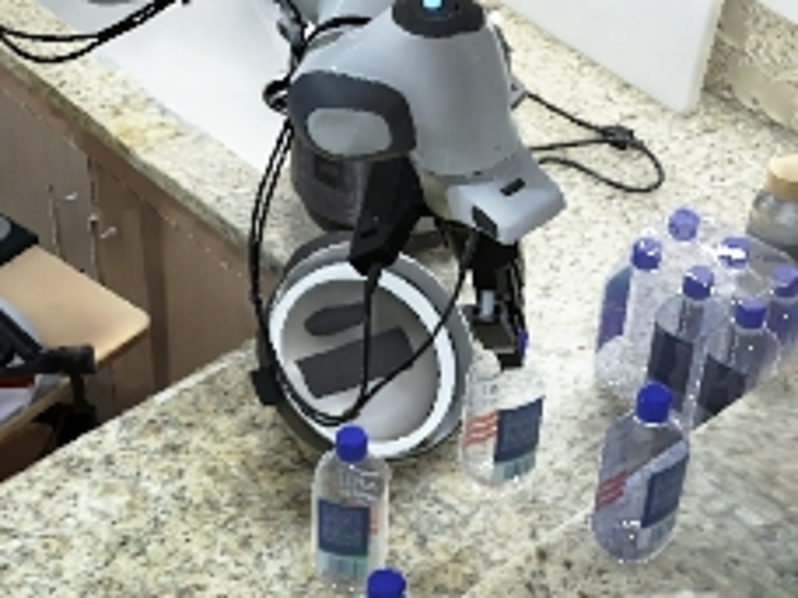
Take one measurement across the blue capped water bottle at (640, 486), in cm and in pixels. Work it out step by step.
Real size: about 7.4 cm
Edges: (595, 479), (682, 493)
Size in the image = sqrt((682 - 595)^2 + (493 - 479)^2) = 88 px
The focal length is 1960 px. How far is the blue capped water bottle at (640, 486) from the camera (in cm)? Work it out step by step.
Distance = focal length * real size / size in the image = 1960 * 7.4 / 88 = 164.8 cm
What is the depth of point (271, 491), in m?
1.912
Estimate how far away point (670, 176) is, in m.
2.282
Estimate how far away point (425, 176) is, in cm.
158.9
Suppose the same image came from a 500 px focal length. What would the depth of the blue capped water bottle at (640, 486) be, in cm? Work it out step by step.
Distance = focal length * real size / size in the image = 500 * 7.4 / 88 = 42.0 cm
